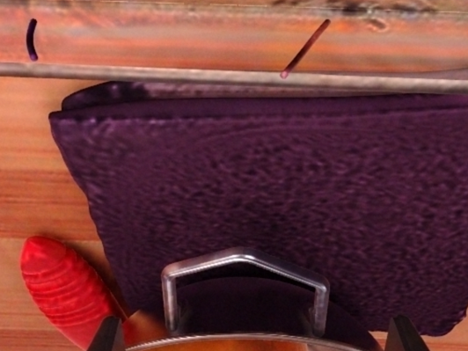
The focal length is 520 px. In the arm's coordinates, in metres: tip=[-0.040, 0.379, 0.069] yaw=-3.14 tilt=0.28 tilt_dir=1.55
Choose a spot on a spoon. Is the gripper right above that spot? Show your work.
Spoon: pixel (87, 296)
Going straight down, the gripper lands at: (251, 188)
Offset right in the picture ≈ -0.050 m
Offset up in the picture ≈ -0.056 m
Picture right, in the arm's axes = (cos(yaw), sin(yaw)) = (cos(-3.14), sin(-3.14)) = (-1.000, -0.002)
Picture up, in the arm's axes = (-sin(yaw), cos(yaw)) = (0.002, -1.000)
Move = offset right × picture right + offset up × picture up = -0.050 × (-1.000, -0.002) + (-0.056) × (0.002, -1.000) = (0.050, 0.056) m
Goal = tip + move = (-0.040, 0.379) + (0.050, 0.056) = (0.010, 0.435) m
Distance to move = √(0.050² + 0.056²) = 0.075 m
Lined up (within 0.02 m)? 0.075 ≥ 0.02, so no
